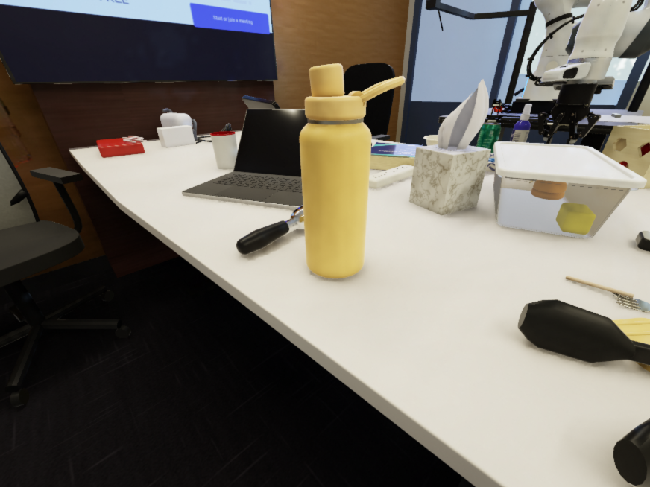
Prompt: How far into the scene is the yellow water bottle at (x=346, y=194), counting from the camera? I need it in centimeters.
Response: 35.4 cm

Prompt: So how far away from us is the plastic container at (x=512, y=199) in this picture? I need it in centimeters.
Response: 52.2 cm

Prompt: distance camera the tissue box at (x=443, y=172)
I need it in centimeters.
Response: 58.7 cm

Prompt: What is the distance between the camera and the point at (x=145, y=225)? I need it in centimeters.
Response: 62.5 cm

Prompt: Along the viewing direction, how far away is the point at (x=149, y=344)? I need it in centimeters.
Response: 127.0 cm

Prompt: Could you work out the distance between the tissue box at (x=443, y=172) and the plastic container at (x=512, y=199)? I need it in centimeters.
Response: 13.5 cm

